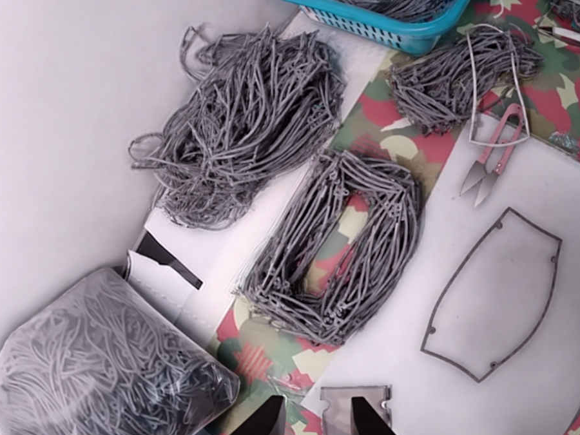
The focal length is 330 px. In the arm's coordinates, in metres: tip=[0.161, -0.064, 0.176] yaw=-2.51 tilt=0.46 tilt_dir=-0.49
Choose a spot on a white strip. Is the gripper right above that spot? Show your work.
White strip: pixel (553, 29)
Spot straight below the gripper: (369, 343)
Offset right in the image ≈ 0.224 m
Offset up in the image ≈ 0.293 m
Image right, in the arm's axes = (cos(yaw), sin(yaw)) = (cos(-2.51), sin(-2.51)) = (-0.807, -0.590)
Image up, in the arm's axes = (-sin(yaw), cos(yaw)) = (0.590, -0.807)
Move = offset right × image right + offset up × image up = 0.224 × (-0.807, -0.590) + 0.293 × (0.590, -0.807) = (-0.008, -0.369) m
Goal = tip + move = (0.161, -0.064) + (-0.008, -0.369) = (0.153, -0.433) m
Distance to move = √((-0.008)² + (-0.369)²) = 0.369 m
Lined up (within 0.02 m)? 0.369 ≥ 0.02, so no
